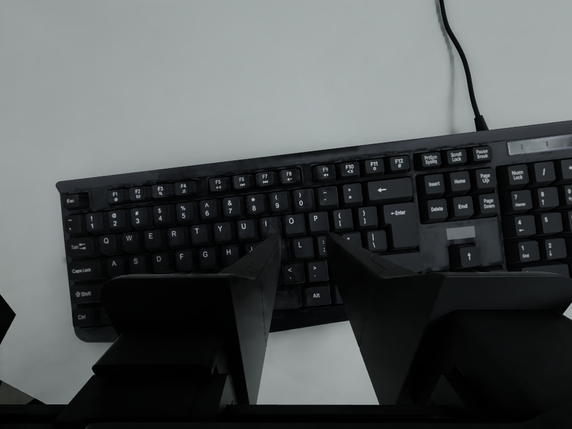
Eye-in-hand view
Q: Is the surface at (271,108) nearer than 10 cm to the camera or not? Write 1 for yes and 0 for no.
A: 0
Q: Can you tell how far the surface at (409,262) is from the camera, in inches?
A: 5.2 in
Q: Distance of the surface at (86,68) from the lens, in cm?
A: 18.0 cm
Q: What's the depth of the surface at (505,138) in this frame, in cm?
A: 13.5 cm
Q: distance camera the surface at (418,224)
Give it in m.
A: 0.138 m
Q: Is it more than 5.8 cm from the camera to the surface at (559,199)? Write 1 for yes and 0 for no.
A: 1
